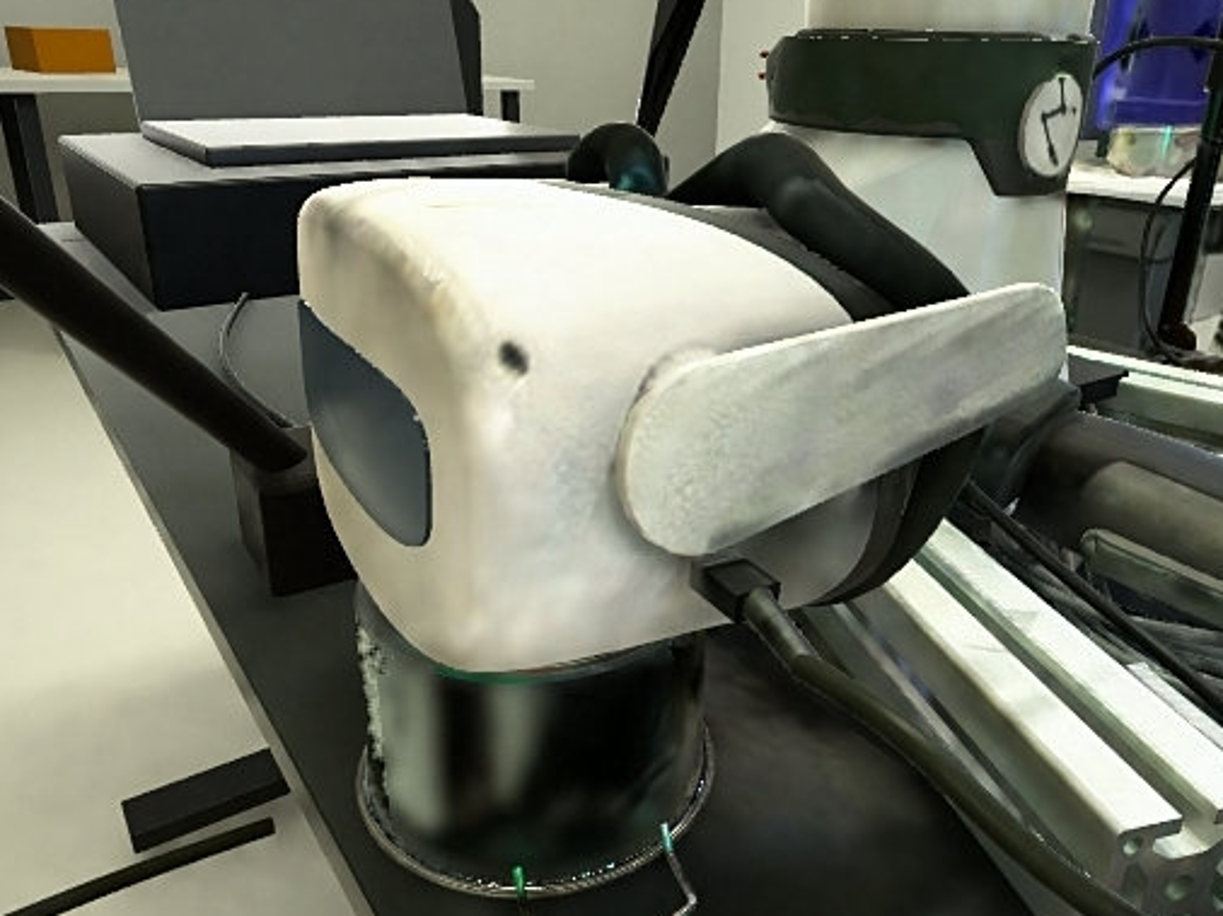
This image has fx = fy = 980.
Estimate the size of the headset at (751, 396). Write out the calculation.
Real size ≈ 15.6 cm
Endpoints: (304, 396), (1041, 396)
Apparent size = 1041 - 304 = 737 px
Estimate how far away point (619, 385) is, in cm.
16.1
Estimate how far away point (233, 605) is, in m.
0.343
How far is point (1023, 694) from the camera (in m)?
0.223
